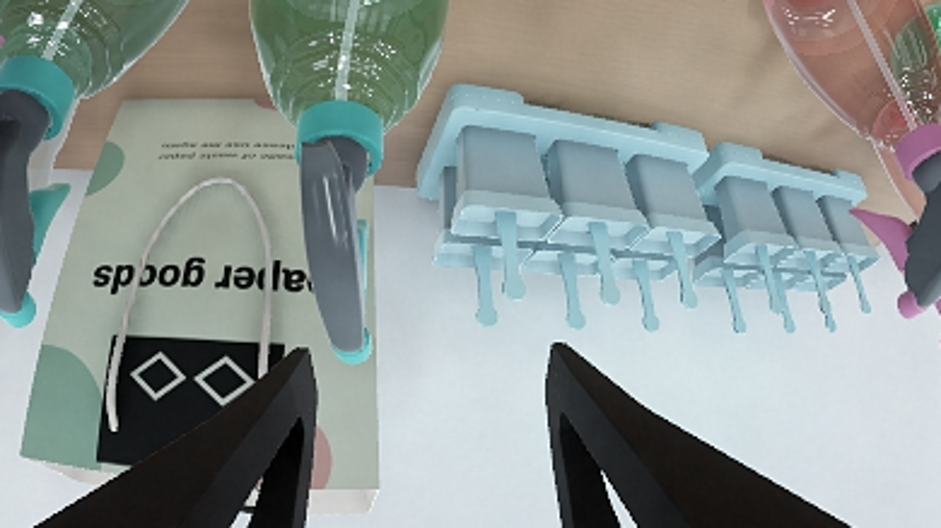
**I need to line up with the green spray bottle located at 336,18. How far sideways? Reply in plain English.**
That's 0.030 m to the left.

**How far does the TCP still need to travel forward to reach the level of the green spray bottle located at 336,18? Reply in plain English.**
Approx. 0.102 m.

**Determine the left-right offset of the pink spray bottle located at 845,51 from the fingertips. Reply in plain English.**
0.193 m to the right, more or less.

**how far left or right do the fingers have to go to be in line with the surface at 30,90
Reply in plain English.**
Best guess: 0.121 m to the left.

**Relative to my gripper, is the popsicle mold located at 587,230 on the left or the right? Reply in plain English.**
Should be right.

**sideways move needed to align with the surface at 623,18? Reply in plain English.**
Maybe 0.113 m to the right.

